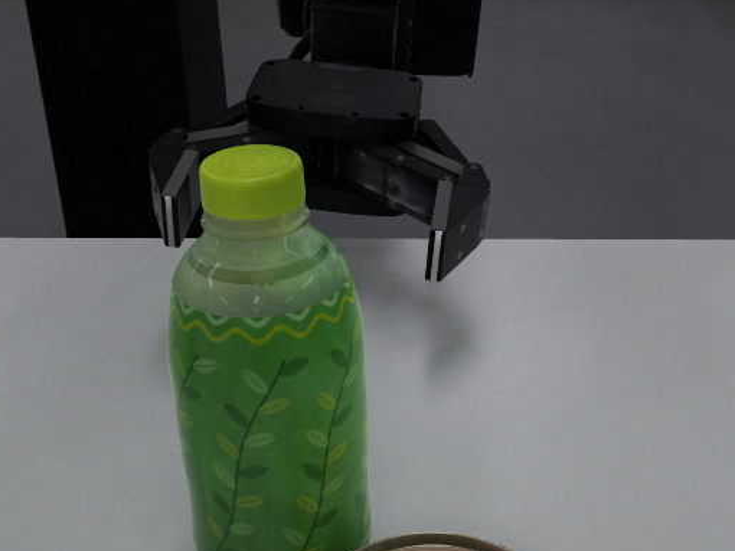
Of the spot at pixel [655, 315] and the green bottle at [258, 375], the one nearer the lens is the green bottle at [258, 375].
Looking at the spot at pixel [79, 273] and the spot at pixel [578, 504], the camera sits closer to the spot at pixel [578, 504].
Between the spot at pixel [729, 498] and the spot at pixel [229, 361], the object deeper in the scene is the spot at pixel [729, 498].
Comparing the spot at pixel [88, 470] and the spot at pixel [381, 315], the smaller distance from the camera belongs to the spot at pixel [88, 470].
